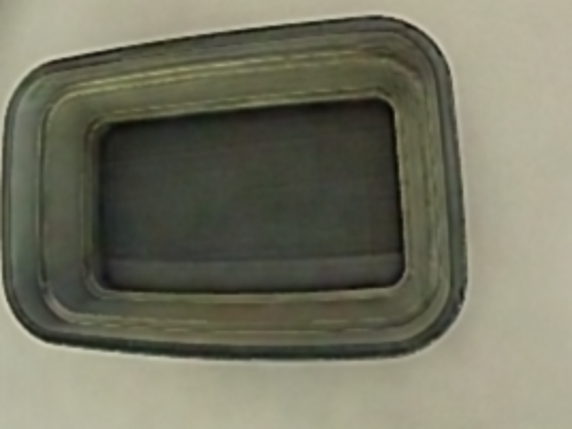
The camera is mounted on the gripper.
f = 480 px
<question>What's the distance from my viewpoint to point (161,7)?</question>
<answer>That's 22.5 cm.</answer>
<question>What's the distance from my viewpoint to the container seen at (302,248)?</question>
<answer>That's 20.7 cm.</answer>
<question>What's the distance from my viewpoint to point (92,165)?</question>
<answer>That's 21.6 cm.</answer>
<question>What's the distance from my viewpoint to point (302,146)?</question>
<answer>That's 20.8 cm.</answer>
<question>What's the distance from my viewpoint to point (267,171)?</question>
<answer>That's 21.0 cm.</answer>
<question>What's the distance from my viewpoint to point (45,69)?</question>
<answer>That's 16.7 cm.</answer>
